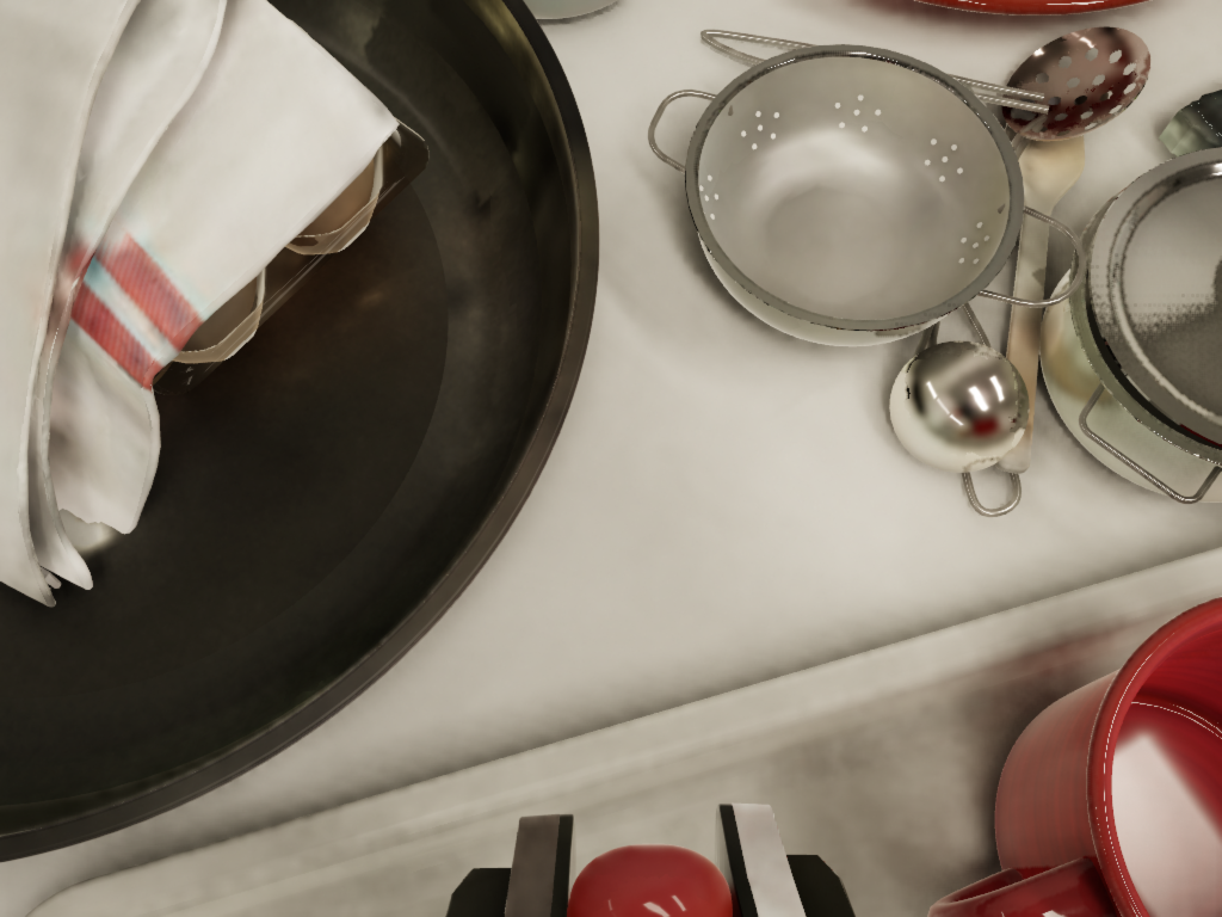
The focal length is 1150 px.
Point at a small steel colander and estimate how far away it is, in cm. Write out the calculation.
Pixel: (816, 232)
Opposite edges: (705, 255), (1011, 145)
Span in pixels = √((1011 - 705)² + (255 - 145)²) = 325 px
Physical span ≈ 9.6 cm
Depth = focal length · physical span / span in pixels = 1150 · 9.6 / 325 = 34.0 cm
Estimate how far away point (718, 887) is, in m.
0.121
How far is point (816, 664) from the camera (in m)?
0.320
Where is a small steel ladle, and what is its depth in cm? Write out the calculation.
Pixel: (940, 410)
Opposite edges: (899, 372), (1018, 441)
Span in pixels = √((1018 - 899)² + (441 - 372)²) = 138 px
Physical span ≈ 3.8 cm
Depth = focal length · physical span / span in pixels = 1150 · 3.8 / 138 = 31.7 cm
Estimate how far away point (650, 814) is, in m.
0.299
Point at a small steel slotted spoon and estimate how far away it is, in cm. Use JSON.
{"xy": [1024, 85], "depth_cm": 38.7}
